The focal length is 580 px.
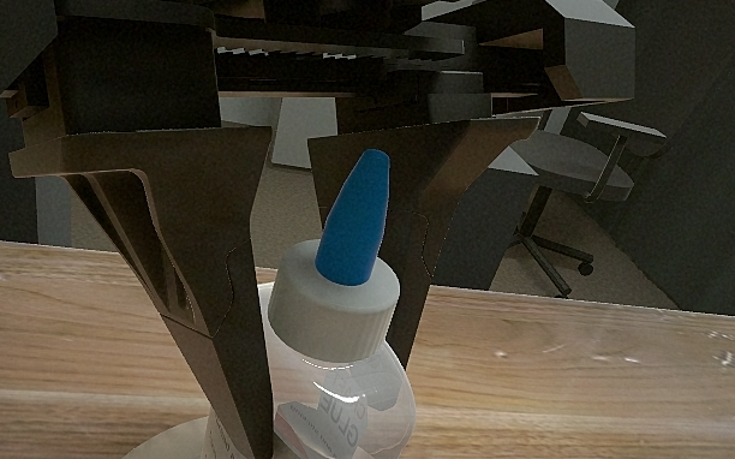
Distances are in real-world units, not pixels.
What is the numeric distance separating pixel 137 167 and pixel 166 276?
4.3cm

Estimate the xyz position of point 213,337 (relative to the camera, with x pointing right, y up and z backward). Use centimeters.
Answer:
(-2.9, -2.0, -10.5)

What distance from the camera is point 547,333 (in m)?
0.366

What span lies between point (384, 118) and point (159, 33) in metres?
0.067

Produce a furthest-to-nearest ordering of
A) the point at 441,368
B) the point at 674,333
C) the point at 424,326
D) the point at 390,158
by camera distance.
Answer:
the point at 674,333 → the point at 424,326 → the point at 441,368 → the point at 390,158

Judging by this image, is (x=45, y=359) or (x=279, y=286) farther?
(x=45, y=359)

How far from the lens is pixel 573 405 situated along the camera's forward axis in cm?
31.1

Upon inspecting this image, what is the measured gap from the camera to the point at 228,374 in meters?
0.109

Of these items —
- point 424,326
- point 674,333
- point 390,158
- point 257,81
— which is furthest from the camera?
point 674,333

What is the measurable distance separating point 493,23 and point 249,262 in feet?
0.302

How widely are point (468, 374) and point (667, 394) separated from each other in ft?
0.413

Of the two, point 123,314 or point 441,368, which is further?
point 441,368

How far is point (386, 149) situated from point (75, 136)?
7.7 centimetres

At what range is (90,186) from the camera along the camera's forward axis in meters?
0.122

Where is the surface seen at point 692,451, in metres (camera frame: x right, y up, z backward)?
(0.170, -0.116, -0.304)

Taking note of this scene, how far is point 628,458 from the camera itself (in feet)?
0.942

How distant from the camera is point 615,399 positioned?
325 mm

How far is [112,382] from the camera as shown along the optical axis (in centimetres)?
24.5

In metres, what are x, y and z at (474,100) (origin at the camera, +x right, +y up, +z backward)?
(0.026, 0.031, -0.142)

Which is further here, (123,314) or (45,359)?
(123,314)

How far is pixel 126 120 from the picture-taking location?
8.4 cm

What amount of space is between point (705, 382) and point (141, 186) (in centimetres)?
37.1

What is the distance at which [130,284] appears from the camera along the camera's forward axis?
1.000 feet
